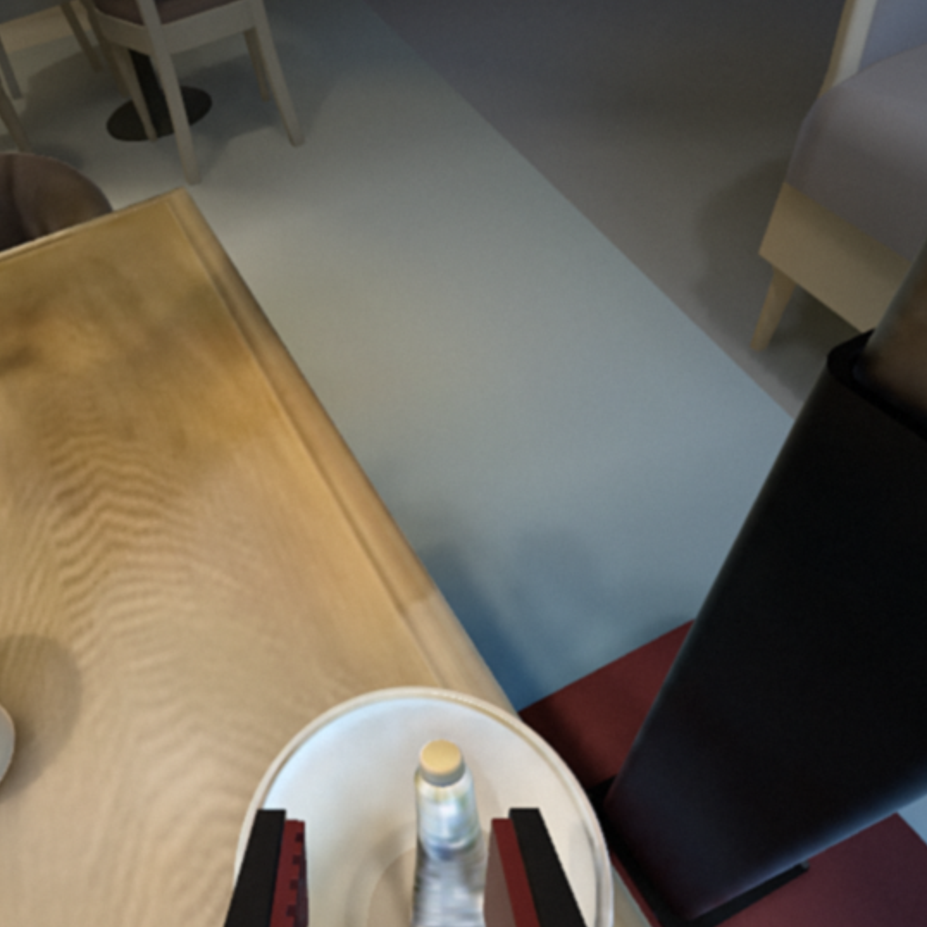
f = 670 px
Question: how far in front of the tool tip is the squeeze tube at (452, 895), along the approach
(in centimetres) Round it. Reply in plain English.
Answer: Projected onto the approach axis, the distance from the fingertips to the squeeze tube at (452, 895) comes to 9 cm.

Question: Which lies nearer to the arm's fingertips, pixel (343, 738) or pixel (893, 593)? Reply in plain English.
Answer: Between pixel (343, 738) and pixel (893, 593), the closer to the fingers is pixel (343, 738).

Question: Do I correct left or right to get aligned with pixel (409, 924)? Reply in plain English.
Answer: To reach pixel (409, 924), the hand has to go right.

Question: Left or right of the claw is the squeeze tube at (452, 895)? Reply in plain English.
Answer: The side of the gripper that the squeeze tube at (452, 895) is on is the right.

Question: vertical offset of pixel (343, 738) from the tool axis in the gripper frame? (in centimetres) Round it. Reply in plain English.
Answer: The gripper's vertical error to pixel (343, 738), expressed in its own frame, is 4 cm down.

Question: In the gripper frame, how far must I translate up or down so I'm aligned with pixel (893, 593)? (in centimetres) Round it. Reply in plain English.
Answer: The up/down move of the end effector in its own frame that lines it up with pixel (893, 593) is 5 cm down.

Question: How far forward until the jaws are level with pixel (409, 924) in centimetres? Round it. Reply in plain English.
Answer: The axial distance from the jaws to pixel (409, 924) is 10 cm.

